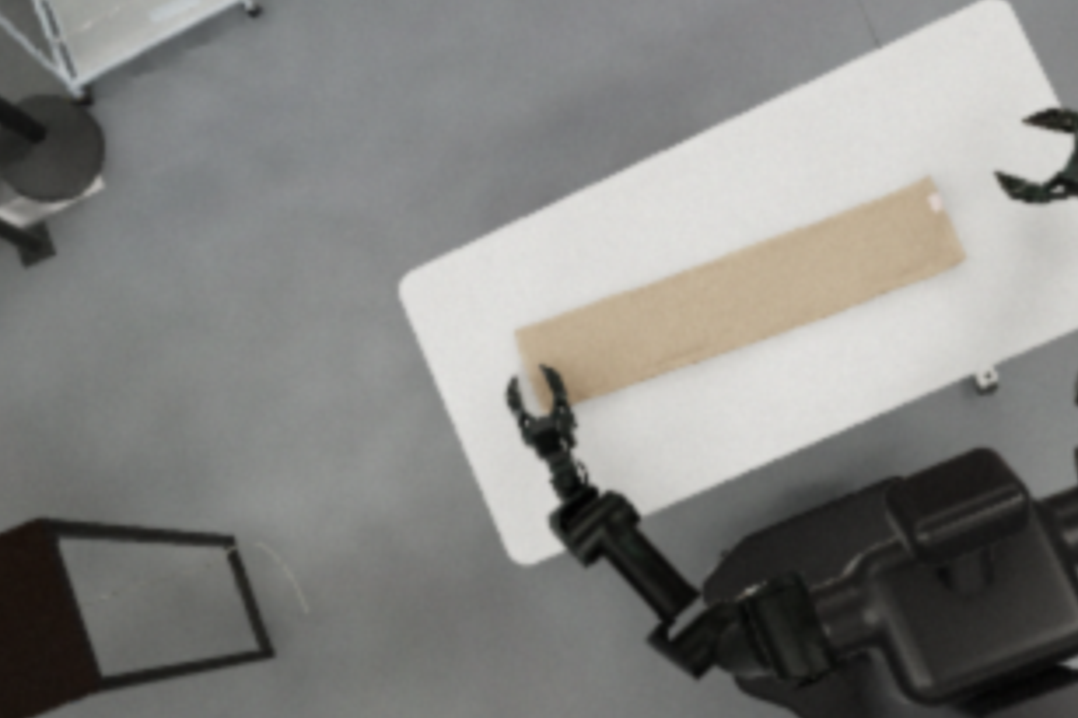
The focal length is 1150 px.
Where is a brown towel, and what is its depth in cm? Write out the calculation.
Location: (778, 267)
Edges: (528, 377), (951, 218)
Size in the image = √((951 - 528)² + (377 - 218)²) = 452 px
Real size ≈ 78.4 cm
Distance from the camera = focal length × real size / size in the image = 1150 × 78.4 / 452 = 199.5 cm
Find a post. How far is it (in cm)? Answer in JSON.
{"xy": [61, 145], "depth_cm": 311.5}
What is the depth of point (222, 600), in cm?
301.7
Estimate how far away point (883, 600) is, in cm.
145.4
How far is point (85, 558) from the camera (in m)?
3.08
